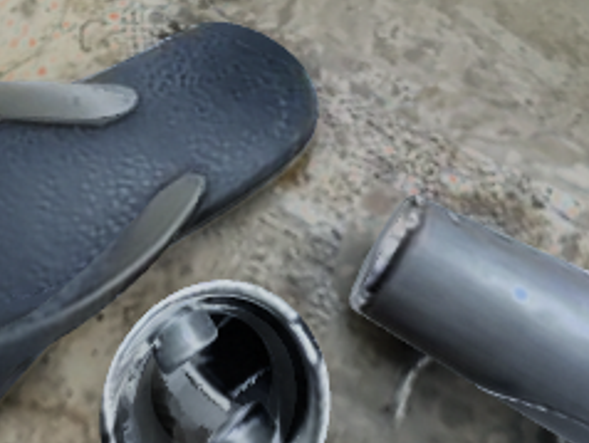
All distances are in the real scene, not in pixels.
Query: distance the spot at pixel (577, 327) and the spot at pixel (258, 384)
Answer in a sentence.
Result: The segment joining the spot at pixel (577, 327) and the spot at pixel (258, 384) has a length of 9.8 centimeters.
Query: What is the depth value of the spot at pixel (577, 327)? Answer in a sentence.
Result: Along the camera's viewing axis, the spot at pixel (577, 327) is 12.7 centimeters out.
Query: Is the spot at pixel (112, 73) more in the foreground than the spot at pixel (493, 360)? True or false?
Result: False
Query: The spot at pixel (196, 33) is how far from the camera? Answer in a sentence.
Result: The distance between the lens and the spot at pixel (196, 33) is 17.9 centimeters.
